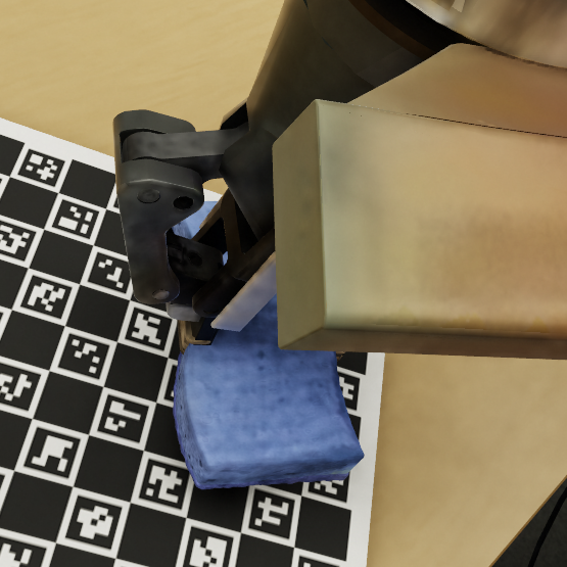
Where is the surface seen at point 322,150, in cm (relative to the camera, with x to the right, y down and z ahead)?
(0.6, -2.1, 13.9)

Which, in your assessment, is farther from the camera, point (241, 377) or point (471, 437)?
point (471, 437)

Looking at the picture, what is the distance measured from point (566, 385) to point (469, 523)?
9.8 cm

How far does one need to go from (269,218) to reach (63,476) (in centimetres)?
12.6

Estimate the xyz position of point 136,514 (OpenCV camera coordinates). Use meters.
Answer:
(-0.052, 0.081, 0.315)

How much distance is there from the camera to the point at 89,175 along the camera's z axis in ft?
1.283

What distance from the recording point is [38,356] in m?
0.336

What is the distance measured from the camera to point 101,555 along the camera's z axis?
0.303 m

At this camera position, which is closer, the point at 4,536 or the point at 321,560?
the point at 4,536

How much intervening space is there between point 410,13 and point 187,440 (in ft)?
0.545

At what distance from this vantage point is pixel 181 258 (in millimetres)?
287

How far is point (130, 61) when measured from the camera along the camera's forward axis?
447 mm

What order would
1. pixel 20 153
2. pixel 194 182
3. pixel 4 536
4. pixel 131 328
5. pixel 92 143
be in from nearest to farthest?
pixel 194 182, pixel 4 536, pixel 131 328, pixel 20 153, pixel 92 143

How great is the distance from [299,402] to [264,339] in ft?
0.088

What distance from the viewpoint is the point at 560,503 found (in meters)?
0.732

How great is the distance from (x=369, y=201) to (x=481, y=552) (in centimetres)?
26.1

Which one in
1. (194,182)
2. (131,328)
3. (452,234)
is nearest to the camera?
(452,234)

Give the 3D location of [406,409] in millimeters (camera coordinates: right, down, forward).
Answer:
(53, 54, 388)

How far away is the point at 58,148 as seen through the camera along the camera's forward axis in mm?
393

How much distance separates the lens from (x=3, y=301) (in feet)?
1.127

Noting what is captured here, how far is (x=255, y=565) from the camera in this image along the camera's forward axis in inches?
12.58

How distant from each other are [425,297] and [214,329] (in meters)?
0.172

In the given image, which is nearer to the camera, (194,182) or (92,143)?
(194,182)
